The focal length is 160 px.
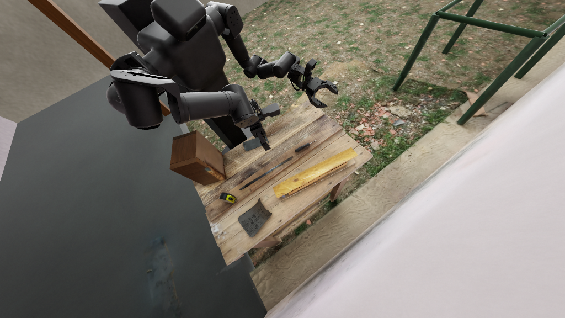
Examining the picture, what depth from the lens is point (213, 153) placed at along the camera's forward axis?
2.886ft

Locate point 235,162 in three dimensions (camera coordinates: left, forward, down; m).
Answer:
(0.270, 0.953, 0.021)

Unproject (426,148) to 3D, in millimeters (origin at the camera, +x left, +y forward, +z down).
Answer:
(-1433, 1637, -101)

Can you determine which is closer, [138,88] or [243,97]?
[138,88]

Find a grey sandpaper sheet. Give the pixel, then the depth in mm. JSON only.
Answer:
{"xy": [252, 217], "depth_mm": 800}

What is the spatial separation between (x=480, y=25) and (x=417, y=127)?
87.6 centimetres

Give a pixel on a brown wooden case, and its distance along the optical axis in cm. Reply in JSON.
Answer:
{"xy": [185, 149], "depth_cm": 75.0}

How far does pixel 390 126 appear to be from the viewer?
1.867 meters

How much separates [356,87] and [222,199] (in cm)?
224.2

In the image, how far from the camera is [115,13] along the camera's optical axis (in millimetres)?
646

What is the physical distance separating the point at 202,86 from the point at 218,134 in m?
0.666

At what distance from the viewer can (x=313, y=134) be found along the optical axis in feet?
3.071

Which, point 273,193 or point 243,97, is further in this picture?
point 273,193

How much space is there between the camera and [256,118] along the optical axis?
582mm

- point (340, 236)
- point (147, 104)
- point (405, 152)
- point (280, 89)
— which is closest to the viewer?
point (147, 104)

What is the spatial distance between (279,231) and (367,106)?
1762 millimetres

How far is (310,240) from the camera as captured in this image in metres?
1.420

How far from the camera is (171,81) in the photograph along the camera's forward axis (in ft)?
1.234

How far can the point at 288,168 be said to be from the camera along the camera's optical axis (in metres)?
0.888

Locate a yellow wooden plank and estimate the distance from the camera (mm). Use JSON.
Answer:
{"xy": [291, 182], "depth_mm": 790}
